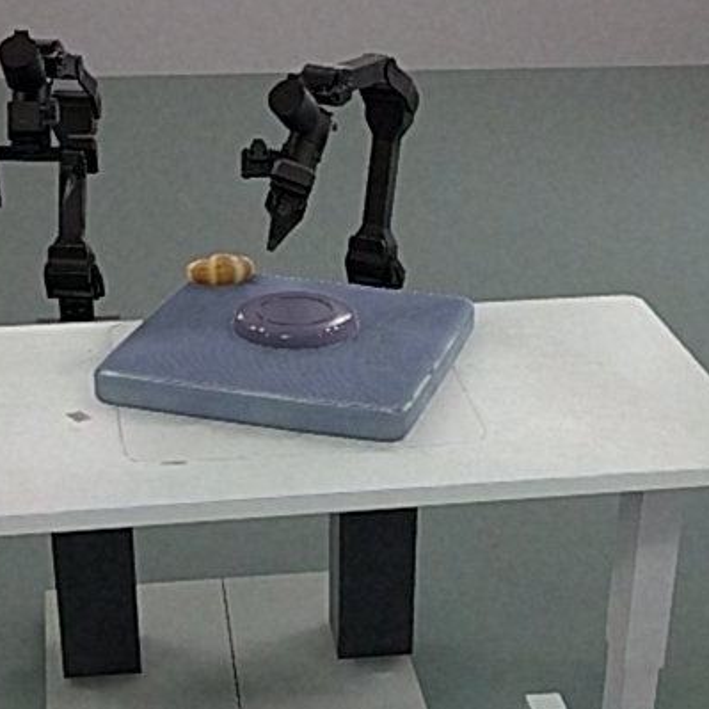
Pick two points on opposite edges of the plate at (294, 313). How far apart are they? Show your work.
Physical size ≈ 17.3 cm
Opposite edges: (232, 320), (356, 320)
Size in pixels = 356 − 232 = 124 px
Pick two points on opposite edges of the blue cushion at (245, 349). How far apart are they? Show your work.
Physical size ≈ 45.3 cm
Opposite edges: (126, 336), (447, 372)
Size in pixels = √((447 − 126)² + (372 − 336)²) = 323 px
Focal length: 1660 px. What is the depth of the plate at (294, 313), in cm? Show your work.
Distance from the camera = focal length × physical size / size in pixels = 1660 × 17.3 / 124 = 231.6 cm
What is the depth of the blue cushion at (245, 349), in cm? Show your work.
Distance from the camera = focal length × physical size / size in pixels = 1660 × 45.3 / 323 = 232.8 cm
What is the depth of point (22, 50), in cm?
228.5
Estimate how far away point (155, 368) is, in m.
2.22
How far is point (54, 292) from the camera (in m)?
2.71
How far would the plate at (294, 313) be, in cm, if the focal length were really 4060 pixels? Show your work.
Distance from the camera = focal length × physical size / size in pixels = 4060 × 17.3 / 124 = 566.4 cm
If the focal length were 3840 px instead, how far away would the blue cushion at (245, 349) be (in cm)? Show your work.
Distance from the camera = focal length × physical size / size in pixels = 3840 × 45.3 / 323 = 538.6 cm
